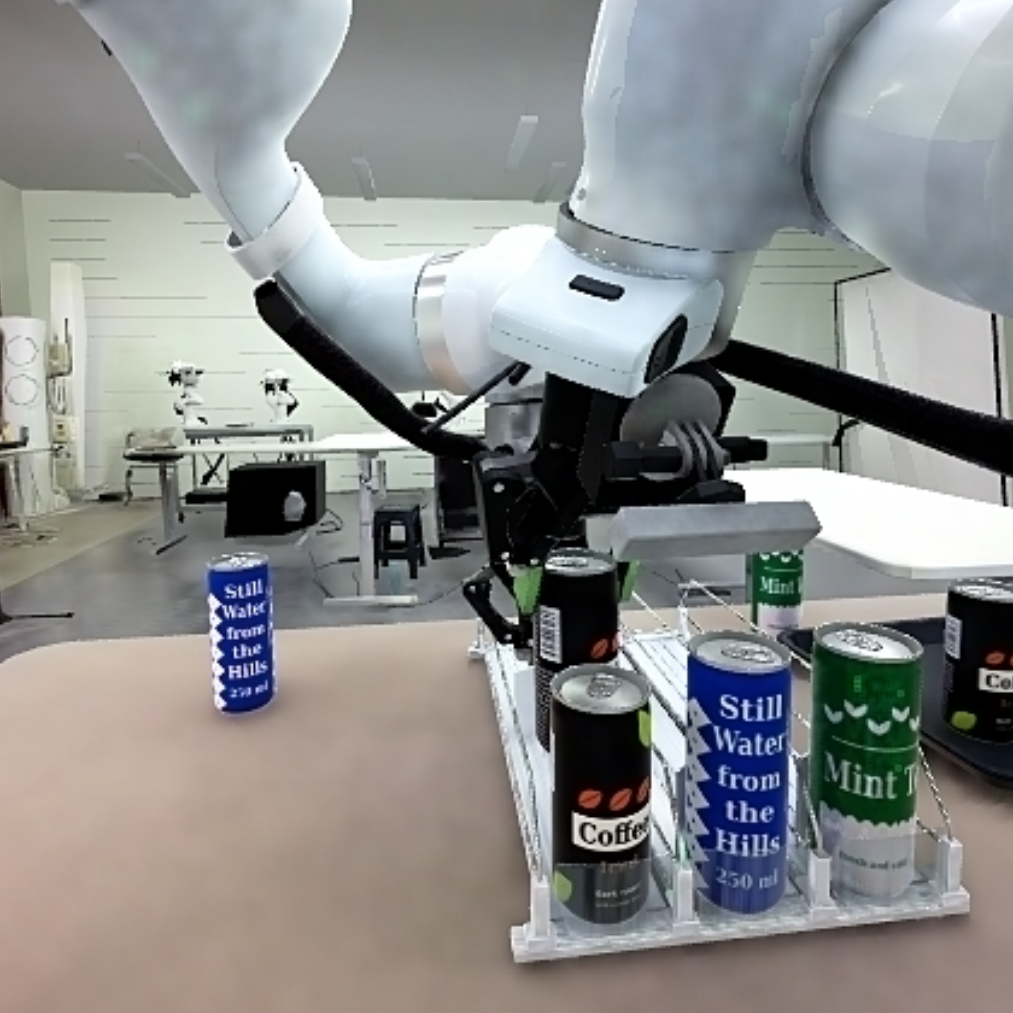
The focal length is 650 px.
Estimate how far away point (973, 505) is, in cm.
148.0
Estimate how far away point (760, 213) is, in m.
0.250
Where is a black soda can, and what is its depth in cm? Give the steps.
Pixel: (606, 729)
Opposite edges: (550, 779), (651, 779)
Span in the image = 651 - 550 = 101 px
True span ≈ 5.1 cm
Distance from the camera = focal length * true span / span in the image = 650 * 5.1 / 101 = 32.8 cm
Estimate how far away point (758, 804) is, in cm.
32.5
